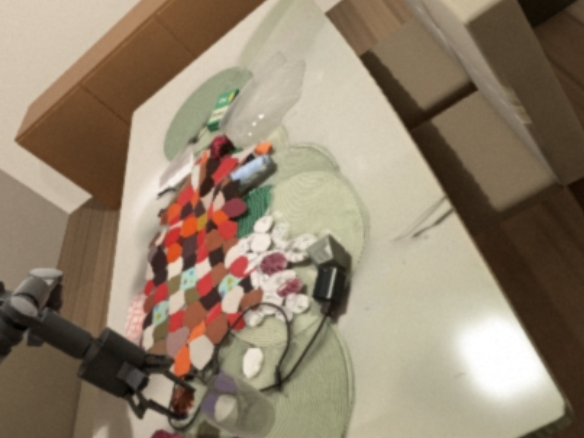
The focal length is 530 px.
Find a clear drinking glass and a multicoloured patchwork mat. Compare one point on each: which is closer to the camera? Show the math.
Clear drinking glass: pixel (247, 403), depth ≈ 85.5 cm
Multicoloured patchwork mat: pixel (193, 192), depth ≈ 150.1 cm
Depths: 85.5 < 150.1
Answer: clear drinking glass
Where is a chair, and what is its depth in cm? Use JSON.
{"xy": [505, 132], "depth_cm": 126.9}
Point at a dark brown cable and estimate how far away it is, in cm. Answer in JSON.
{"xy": [276, 376], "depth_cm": 94.1}
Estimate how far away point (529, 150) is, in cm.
119.7
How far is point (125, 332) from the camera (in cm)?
135.7
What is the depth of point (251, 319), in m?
1.064
